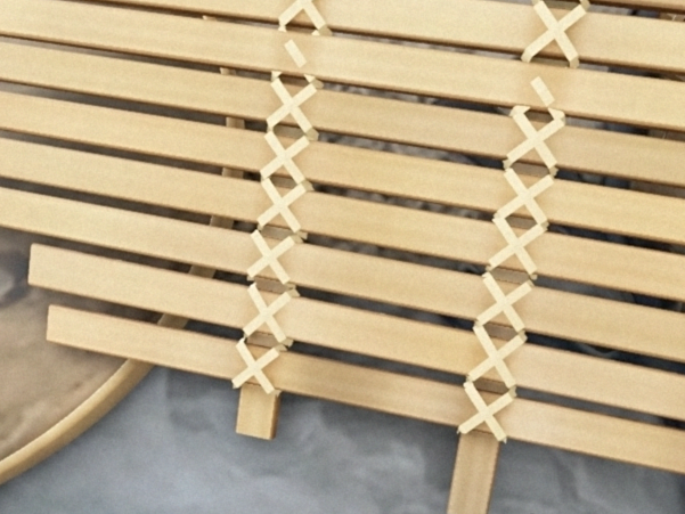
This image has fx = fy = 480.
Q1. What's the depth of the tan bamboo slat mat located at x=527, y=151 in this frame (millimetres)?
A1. 148

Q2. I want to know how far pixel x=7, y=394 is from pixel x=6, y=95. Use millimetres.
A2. 106

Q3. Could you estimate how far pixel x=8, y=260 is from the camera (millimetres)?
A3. 218

